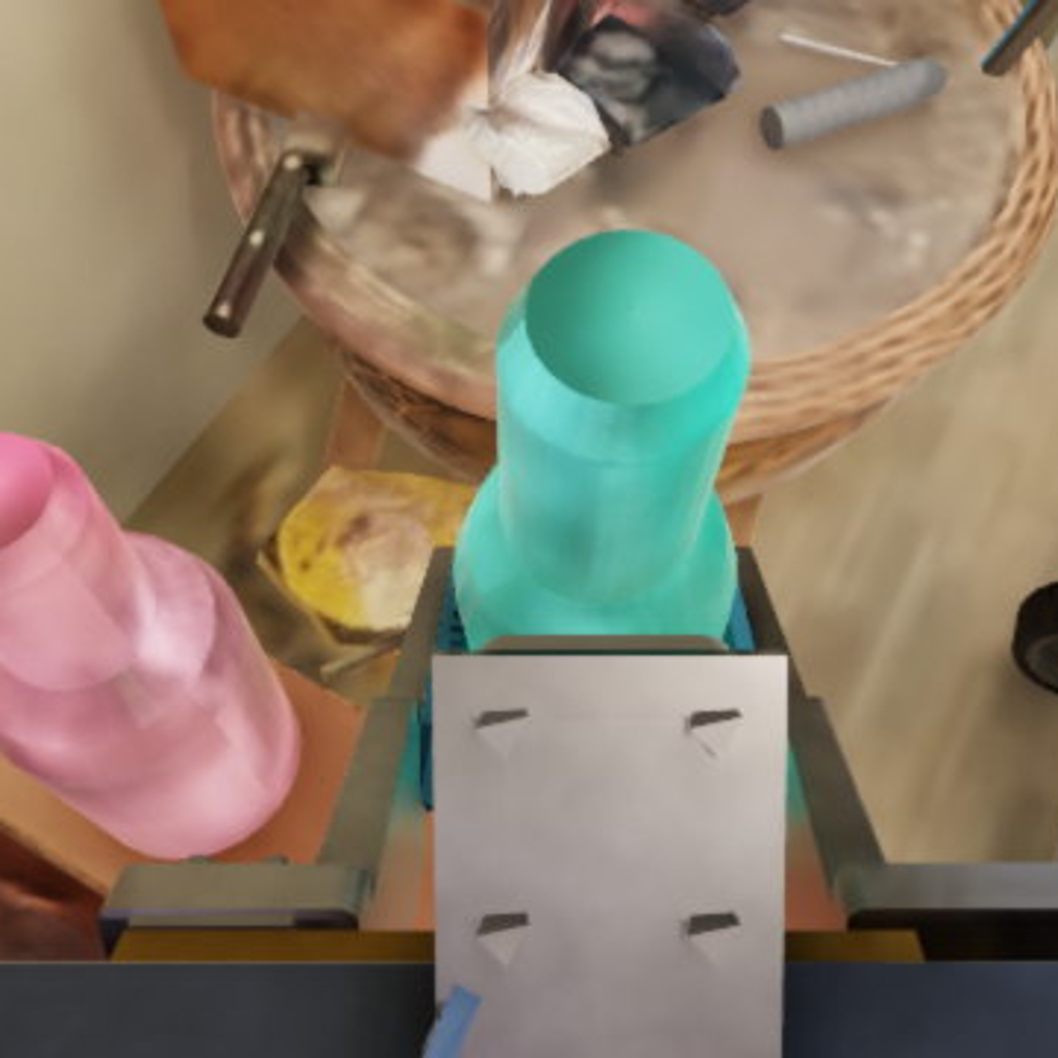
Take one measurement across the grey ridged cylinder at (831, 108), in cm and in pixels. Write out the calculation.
Physical span ≈ 11.9 cm
Opposite edges: (761, 131), (945, 72)
Span in pixels = sqrt((945 - 761)^2 + (131 - 72)^2) = 193 px
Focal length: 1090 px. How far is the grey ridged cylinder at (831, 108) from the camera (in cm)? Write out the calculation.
Distance from the camera = focal length * physical span / span in pixels = 1090 * 11.9 / 193 = 67.2 cm
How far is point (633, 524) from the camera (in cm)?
12.3
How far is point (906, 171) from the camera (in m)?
0.637
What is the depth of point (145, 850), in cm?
25.7
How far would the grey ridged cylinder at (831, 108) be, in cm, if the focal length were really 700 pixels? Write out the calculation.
Distance from the camera = focal length * physical span / span in pixels = 700 * 11.9 / 193 = 43.2 cm
